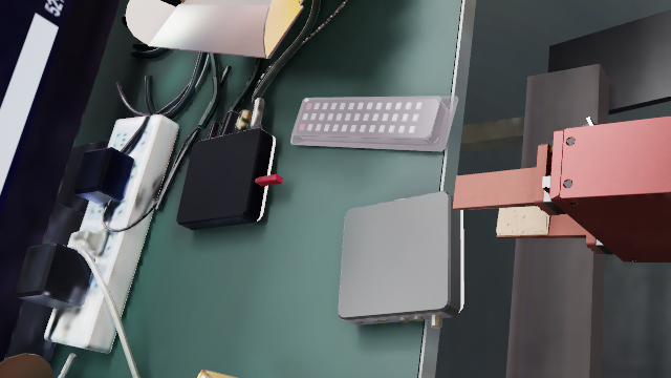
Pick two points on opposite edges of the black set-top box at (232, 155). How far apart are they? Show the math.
Real span ~ 13.3 cm
Edges: (217, 226), (243, 110)
Span in pixels = sqrt((243 - 217)**2 + (226 - 110)**2) = 119 px
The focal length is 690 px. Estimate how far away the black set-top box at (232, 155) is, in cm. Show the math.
Depth = focal length * real span / span in pixels = 690 * 13.3 / 119 = 77.1 cm
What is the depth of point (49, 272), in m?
0.754
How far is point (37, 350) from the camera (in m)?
0.854
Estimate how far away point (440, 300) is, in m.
0.539
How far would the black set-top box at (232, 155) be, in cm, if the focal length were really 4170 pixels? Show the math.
Depth = focal length * real span / span in pixels = 4170 * 13.3 / 119 = 466.1 cm
